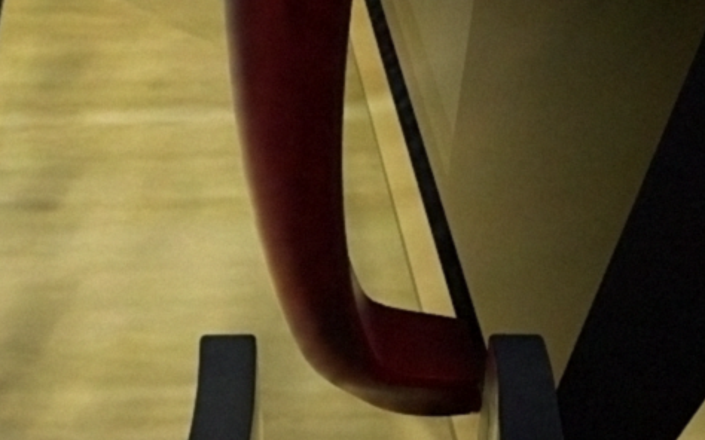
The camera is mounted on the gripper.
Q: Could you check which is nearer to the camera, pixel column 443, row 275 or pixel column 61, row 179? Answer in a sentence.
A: In this photo, of pixel column 443, row 275 and pixel column 61, row 179, the one closer to the camera is pixel column 443, row 275.
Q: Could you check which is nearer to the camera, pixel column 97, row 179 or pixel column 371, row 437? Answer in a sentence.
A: In this photo, of pixel column 97, row 179 and pixel column 371, row 437, the one closer to the camera is pixel column 371, row 437.
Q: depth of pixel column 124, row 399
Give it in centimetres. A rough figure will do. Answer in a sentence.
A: The z-distance from the camera to pixel column 124, row 399 is 30 centimetres.
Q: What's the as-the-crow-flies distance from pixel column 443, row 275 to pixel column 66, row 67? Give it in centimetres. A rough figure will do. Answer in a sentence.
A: Pixel column 443, row 275 and pixel column 66, row 67 are 21 centimetres apart.
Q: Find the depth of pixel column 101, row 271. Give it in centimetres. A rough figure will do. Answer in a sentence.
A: Pixel column 101, row 271 has a depth from the camera of 32 centimetres.
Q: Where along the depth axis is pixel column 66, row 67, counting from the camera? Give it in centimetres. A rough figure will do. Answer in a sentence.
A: The range from the camera to pixel column 66, row 67 is 37 centimetres.
